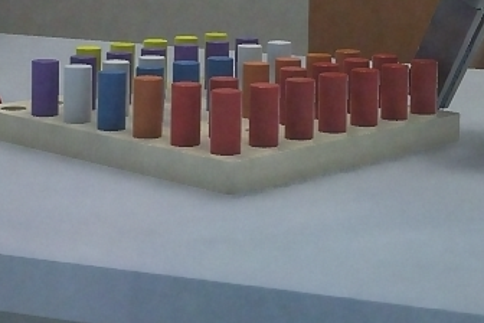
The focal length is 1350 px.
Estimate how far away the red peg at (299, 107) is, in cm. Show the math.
Real size ≈ 3.1 cm
Endpoints: (298, 141), (300, 77)
Size in pixels = √((300 - 298)² + (141 - 77)²) = 64 px
Depth = focal length × real size / size in pixels = 1350 × 3.1 / 64 = 65.4 cm
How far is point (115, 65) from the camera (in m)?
0.70
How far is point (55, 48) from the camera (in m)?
1.10
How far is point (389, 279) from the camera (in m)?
0.48
